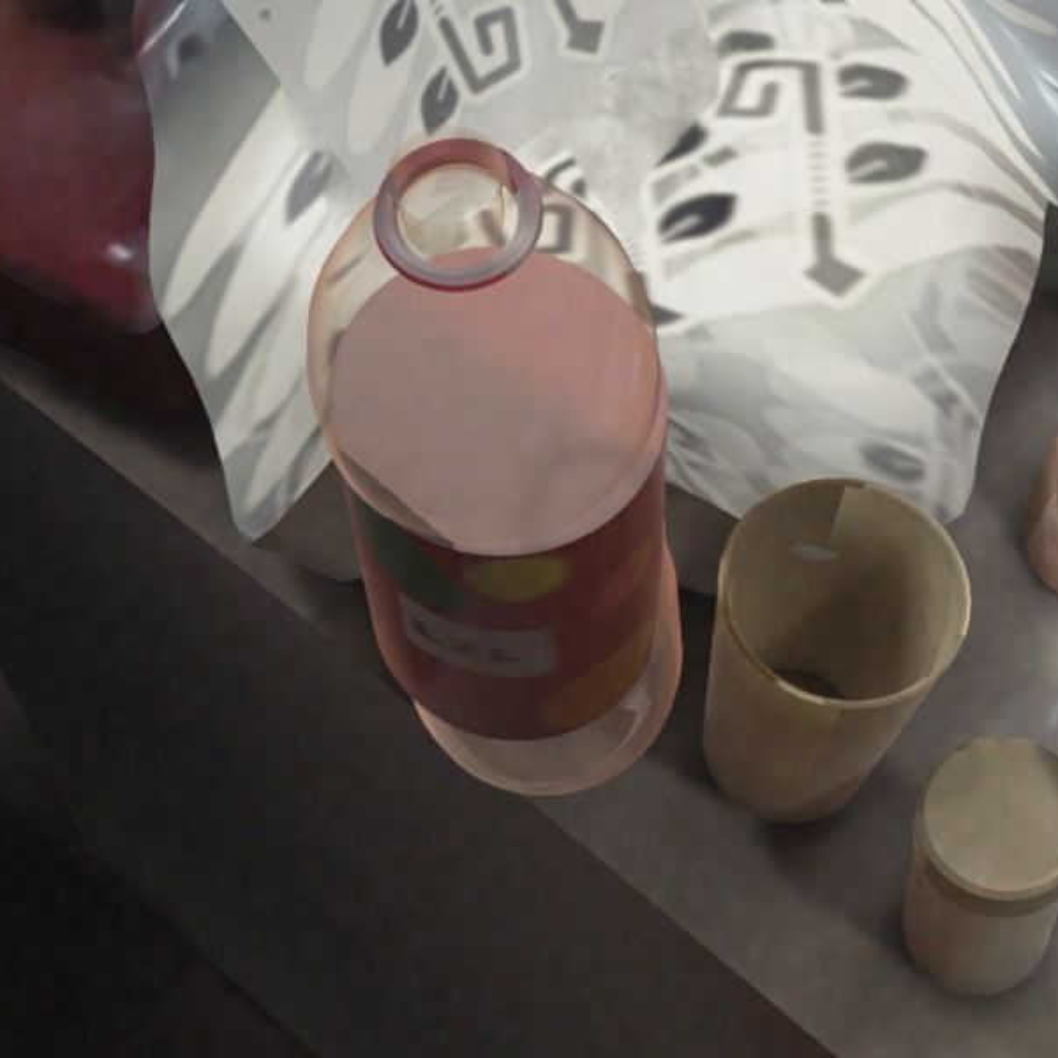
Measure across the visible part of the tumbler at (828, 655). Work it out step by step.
True span ≈ 6.5 cm
Edge pixels: (719, 575), (910, 715)
Span in pixels = √((910 − 719)² + (715 − 575)²) = 237 px
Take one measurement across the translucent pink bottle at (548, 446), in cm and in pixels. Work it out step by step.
True span ≈ 8.2 cm
Edge pixels: (347, 502), (667, 414)
Span in pixels = √((667 − 347)² + (502 − 414)²) = 332 px
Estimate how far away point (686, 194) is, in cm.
82.5
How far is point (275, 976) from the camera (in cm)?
138.8
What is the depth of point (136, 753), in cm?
123.2
